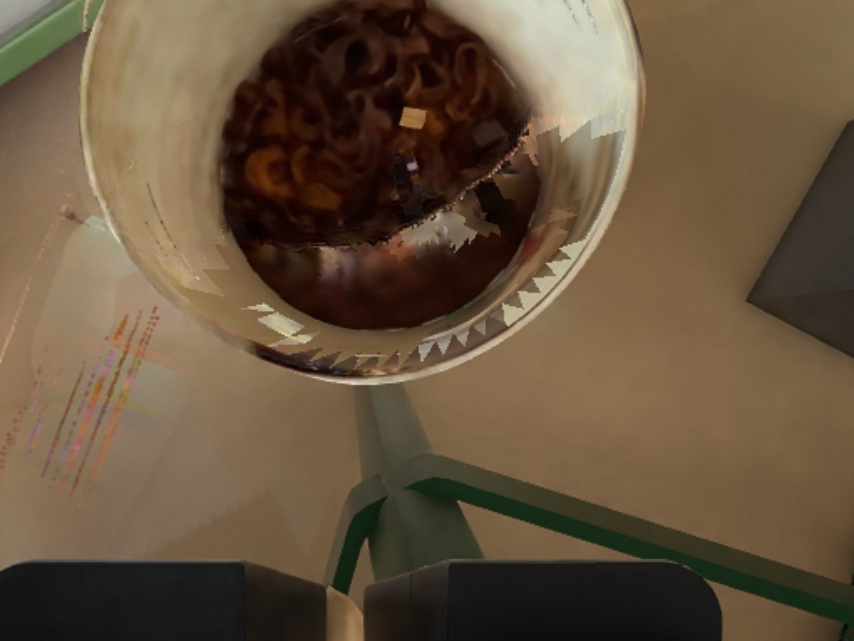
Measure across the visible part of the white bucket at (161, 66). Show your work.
Real span ≈ 24.5 cm
Opposite edges: (88, 181), (627, 181)
Span in the image = 627 − 88 = 539 px
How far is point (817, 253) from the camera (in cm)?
58.3
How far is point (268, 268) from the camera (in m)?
0.622
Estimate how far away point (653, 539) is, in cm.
43.9
